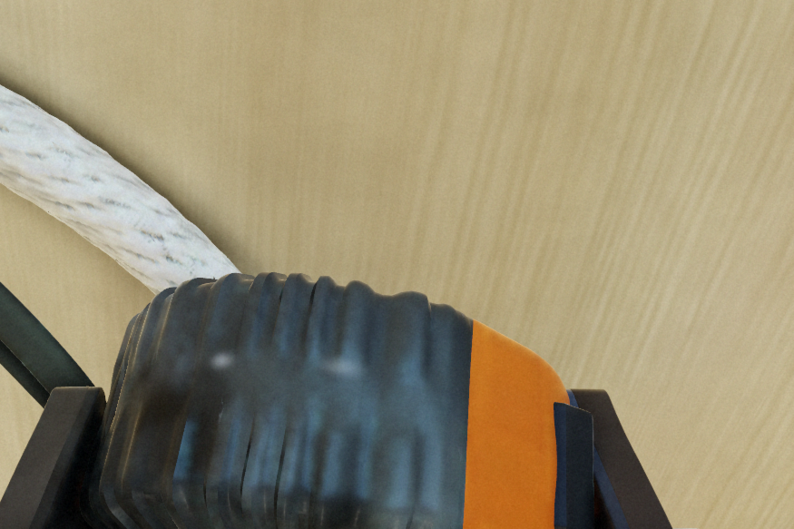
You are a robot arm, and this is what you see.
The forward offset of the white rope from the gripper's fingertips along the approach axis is 54mm.
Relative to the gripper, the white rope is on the left.
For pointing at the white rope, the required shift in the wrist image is up.
